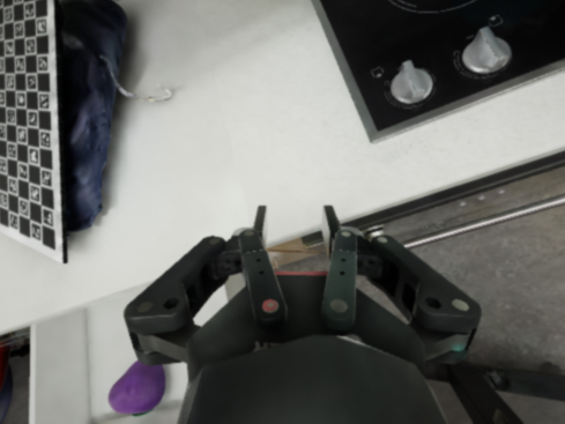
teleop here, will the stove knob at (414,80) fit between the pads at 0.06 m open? yes
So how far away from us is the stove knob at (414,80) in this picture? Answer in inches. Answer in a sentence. The distance between the lens and the stove knob at (414,80) is 10.8 in.
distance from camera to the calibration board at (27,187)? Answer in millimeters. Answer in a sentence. The calibration board at (27,187) lies at roughly 392 mm from the camera.
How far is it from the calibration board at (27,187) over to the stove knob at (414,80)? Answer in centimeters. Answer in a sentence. Between the calibration board at (27,187) and the stove knob at (414,80), the distance is 53.5 cm.
